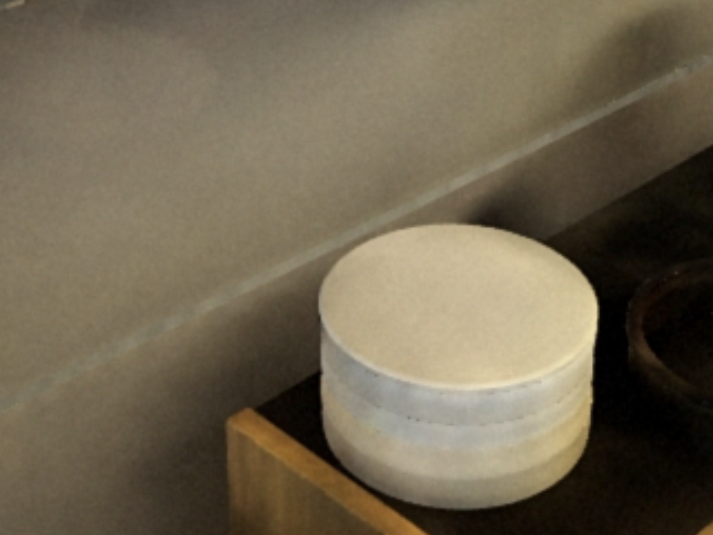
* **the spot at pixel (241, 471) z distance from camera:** 41 centimetres.
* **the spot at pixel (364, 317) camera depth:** 39 centimetres.
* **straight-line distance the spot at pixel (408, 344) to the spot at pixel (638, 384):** 7 centimetres.
